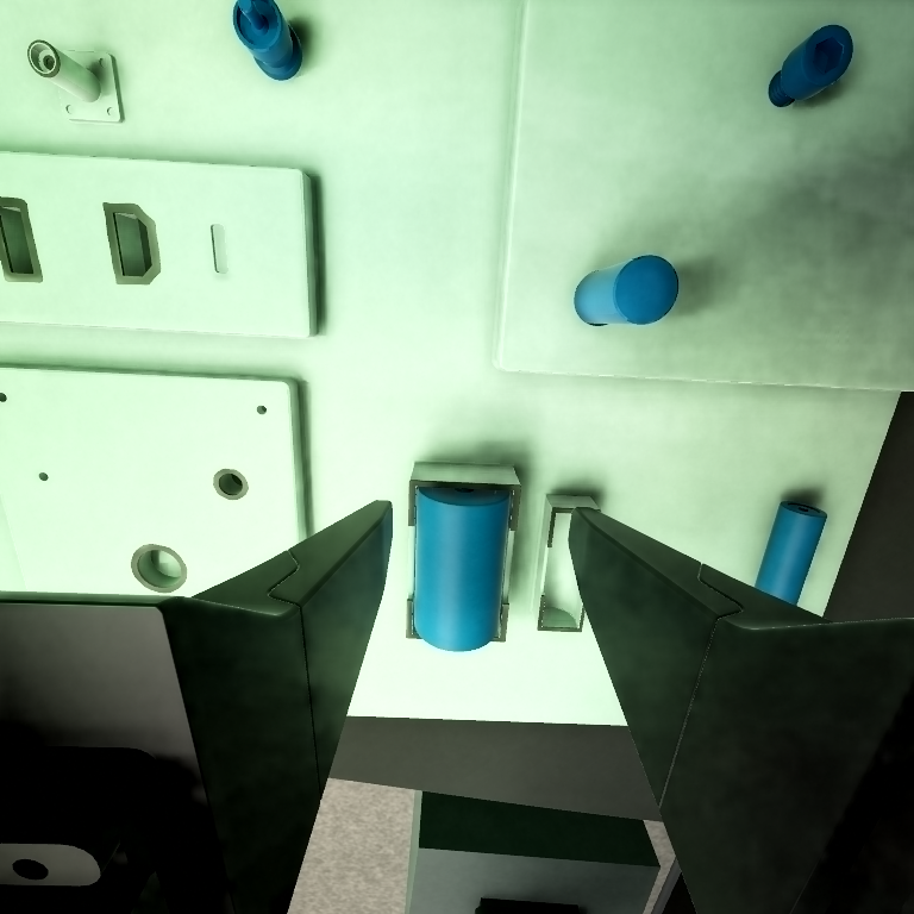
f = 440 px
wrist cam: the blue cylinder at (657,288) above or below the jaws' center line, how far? To bring the jaws onto the blue cylinder at (657,288) vertically in the wrist view, the gripper should travel 5.4 cm up.
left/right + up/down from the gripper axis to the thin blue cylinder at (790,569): To line the gripper up with the thin blue cylinder at (790,569) in its own frame, it should move 12.3 cm right and 4.6 cm down.
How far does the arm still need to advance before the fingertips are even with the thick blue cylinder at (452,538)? The gripper's remaining advance to be level with the thick blue cylinder at (452,538) is 3.0 cm.
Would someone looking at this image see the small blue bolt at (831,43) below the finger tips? Nope.
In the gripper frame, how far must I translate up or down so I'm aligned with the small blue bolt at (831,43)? In the gripper frame, the vertical correction needed to align with the small blue bolt at (831,43) is 11.2 cm up.
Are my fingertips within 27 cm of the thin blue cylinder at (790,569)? yep
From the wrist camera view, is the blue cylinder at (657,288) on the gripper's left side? nope
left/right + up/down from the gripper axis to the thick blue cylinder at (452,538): Along its own axes, the gripper should go toward the thick blue cylinder at (452,538) by 0.7 cm left and 2.2 cm down.
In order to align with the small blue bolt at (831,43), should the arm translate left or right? To bring the tool in line with the small blue bolt at (831,43), nudge it right.
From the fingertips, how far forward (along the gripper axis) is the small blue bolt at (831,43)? Along the gripper's pointing direction, the small blue bolt at (831,43) lies ahead of the fingertips by 4.4 cm.
